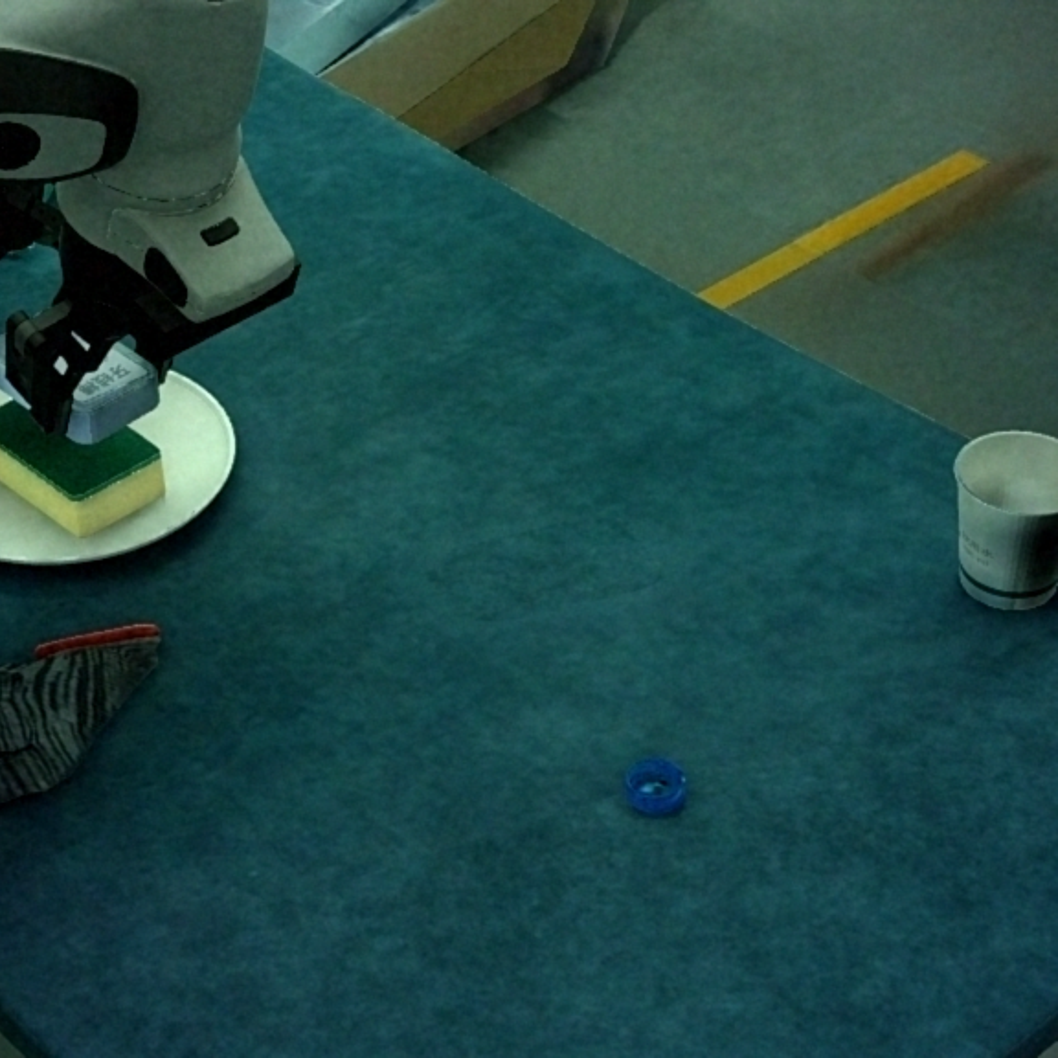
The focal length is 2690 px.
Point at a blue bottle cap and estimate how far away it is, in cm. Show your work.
Location: (643, 777)
Opposite edges: (626, 786), (685, 786)
Size in pixels = 685 - 626 = 59 px
Physical size ~ 3.0 cm
Distance from the camera = focal length * physical size / size in pixels = 2690 * 3.0 / 59 = 136.8 cm
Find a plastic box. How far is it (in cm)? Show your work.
Location: (94, 432)
Opposite edges: (69, 438), (159, 401)
Size in pixels = sqrt((159 - 69)**2 + (438 - 401)**2) = 97 px
Physical size ~ 5.7 cm
Distance from the camera = focal length * physical size / size in pixels = 2690 * 5.7 / 97 = 158.1 cm
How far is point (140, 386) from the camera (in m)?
1.497
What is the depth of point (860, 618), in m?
1.480
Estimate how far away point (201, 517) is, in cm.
156.9
